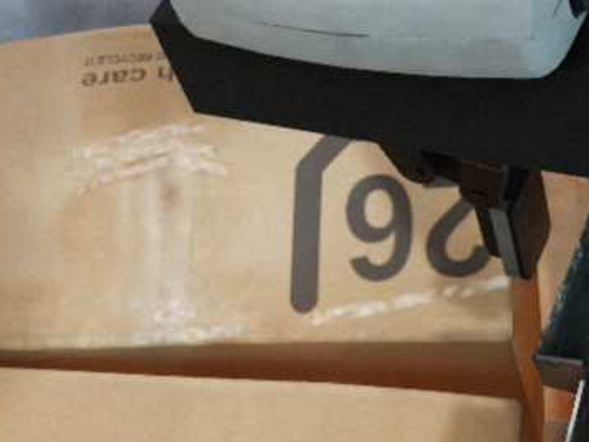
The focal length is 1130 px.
### How far away does point (373, 249) sit from the point where this was shot in centimetres?
41.4 cm

### Is point (114, 33) less than 80 cm from the camera?
yes

### Calculate the distance from point (373, 249) to point (374, 295). [centimetres]
1.8 cm

### Determine the distance from point (356, 315) to point (114, 33). [centimetres]
17.0 cm

### How do point (356, 315) and point (426, 134) compare, which is closer to the camera?
point (426, 134)

### How far off is point (288, 221) from whoever took this picture in centimetres?
42.6 cm

### Quick check: how far is point (426, 134) from point (288, 221) in centimetres?
22.7 cm

